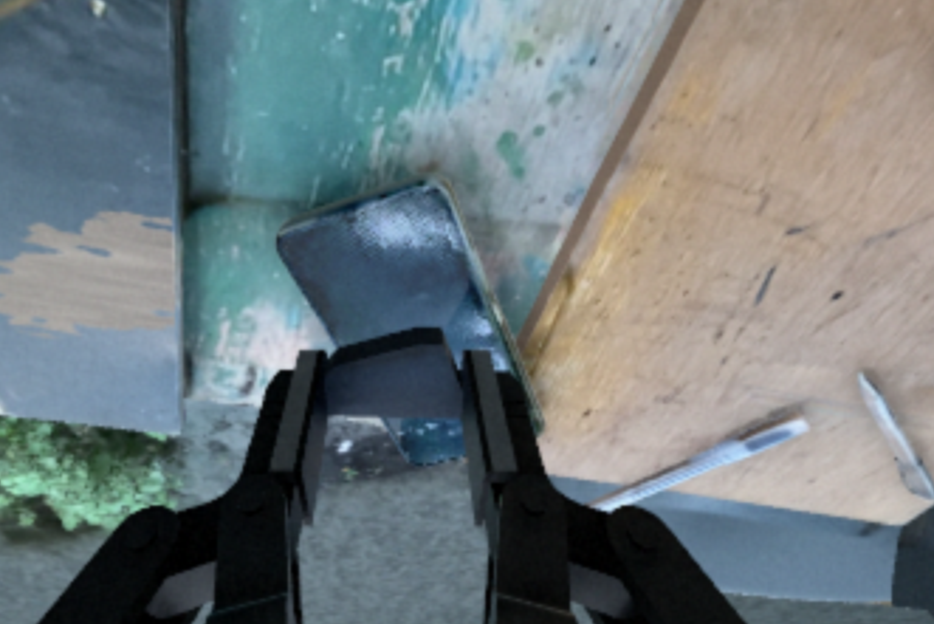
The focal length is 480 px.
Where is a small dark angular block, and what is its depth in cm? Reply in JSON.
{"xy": [419, 365], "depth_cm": 12.3}
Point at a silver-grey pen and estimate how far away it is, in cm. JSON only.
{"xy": [921, 478], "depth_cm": 27.9}
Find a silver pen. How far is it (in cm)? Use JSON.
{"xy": [689, 470], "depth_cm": 27.9}
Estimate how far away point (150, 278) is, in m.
0.208
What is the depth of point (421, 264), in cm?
20.1
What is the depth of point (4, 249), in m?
0.199
